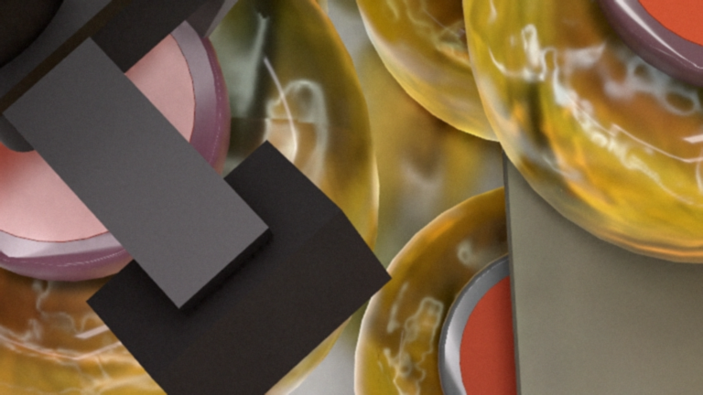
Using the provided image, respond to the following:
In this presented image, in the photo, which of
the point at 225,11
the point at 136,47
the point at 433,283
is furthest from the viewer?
the point at 433,283

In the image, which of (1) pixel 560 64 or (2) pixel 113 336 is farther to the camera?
(1) pixel 560 64

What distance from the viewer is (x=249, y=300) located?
362 millimetres

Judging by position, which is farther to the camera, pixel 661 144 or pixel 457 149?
pixel 457 149

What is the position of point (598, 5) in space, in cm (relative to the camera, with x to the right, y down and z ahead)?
(5.9, -4.6, 52.5)

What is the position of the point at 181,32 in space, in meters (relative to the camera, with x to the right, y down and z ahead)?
(-0.038, -0.037, 0.487)

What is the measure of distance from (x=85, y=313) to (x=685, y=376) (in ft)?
0.681

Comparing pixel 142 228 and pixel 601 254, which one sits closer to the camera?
pixel 142 228

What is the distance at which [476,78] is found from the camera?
578 millimetres

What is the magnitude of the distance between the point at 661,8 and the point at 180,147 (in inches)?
6.98

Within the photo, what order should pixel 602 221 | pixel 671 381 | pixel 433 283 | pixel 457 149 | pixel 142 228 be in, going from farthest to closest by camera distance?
pixel 457 149 → pixel 433 283 → pixel 671 381 → pixel 602 221 → pixel 142 228

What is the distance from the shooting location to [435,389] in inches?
26.04

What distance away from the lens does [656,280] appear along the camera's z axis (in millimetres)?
631

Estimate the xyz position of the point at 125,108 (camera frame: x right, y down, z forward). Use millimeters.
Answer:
(-38, -15, 372)

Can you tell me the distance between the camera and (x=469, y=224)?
26.71 inches

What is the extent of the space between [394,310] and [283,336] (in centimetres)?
30.5

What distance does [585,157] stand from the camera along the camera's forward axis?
536 millimetres

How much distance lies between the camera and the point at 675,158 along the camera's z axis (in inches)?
20.70

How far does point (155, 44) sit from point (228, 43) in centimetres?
8.2

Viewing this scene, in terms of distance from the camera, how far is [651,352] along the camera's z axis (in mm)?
628

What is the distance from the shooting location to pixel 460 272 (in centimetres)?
66.8

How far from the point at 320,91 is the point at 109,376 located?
0.268ft

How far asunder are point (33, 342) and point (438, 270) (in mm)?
205
